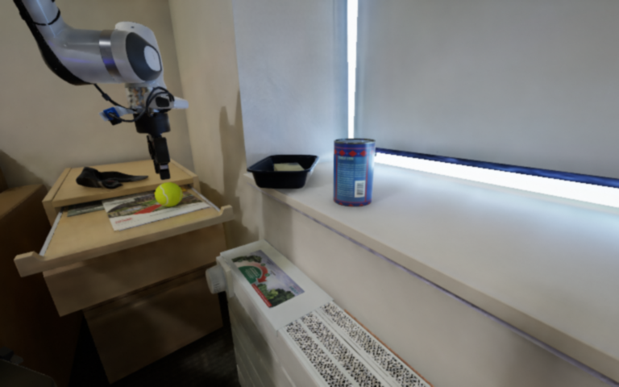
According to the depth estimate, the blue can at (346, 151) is 43.2 cm from the camera.
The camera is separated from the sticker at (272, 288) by 51.0 cm.
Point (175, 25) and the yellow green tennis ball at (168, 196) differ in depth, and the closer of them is the yellow green tennis ball at (168, 196).
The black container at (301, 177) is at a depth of 55.5 cm.
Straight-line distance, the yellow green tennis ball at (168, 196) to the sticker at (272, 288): 38.6 cm.
